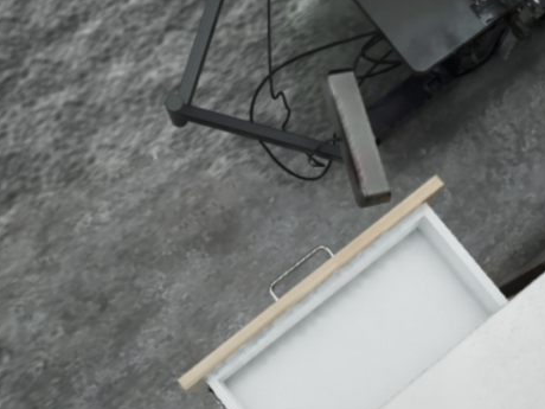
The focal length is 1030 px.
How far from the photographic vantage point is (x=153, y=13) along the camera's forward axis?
2373 millimetres

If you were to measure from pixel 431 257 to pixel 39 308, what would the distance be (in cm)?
104.8

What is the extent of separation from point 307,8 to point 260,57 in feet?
0.522

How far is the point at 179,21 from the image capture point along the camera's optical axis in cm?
236.7

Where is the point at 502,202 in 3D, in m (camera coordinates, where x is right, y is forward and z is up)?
(0.509, 2.263, 0.005)

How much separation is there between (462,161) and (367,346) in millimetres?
886

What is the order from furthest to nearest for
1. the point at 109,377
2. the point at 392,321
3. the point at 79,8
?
the point at 79,8 > the point at 109,377 > the point at 392,321

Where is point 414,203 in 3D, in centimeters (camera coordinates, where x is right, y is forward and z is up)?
(19.5, 141.6, 0.2)

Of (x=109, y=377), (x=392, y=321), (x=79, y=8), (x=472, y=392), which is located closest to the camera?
(x=472, y=392)

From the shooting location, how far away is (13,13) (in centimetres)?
238.3

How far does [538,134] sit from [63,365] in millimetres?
1160

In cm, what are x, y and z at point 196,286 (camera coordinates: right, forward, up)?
(-16.6, 224.8, -17.8)

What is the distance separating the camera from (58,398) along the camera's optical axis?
2.210m

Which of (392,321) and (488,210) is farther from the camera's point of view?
(488,210)

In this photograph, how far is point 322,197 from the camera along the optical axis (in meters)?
2.278

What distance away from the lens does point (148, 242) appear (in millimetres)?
2270

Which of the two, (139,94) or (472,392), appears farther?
(139,94)

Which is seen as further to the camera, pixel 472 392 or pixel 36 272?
pixel 36 272

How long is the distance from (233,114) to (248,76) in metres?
0.094

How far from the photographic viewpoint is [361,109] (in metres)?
1.207

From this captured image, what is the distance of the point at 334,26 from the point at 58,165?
2.291 feet

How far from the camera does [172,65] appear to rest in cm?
234.7

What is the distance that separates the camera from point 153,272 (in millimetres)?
2257
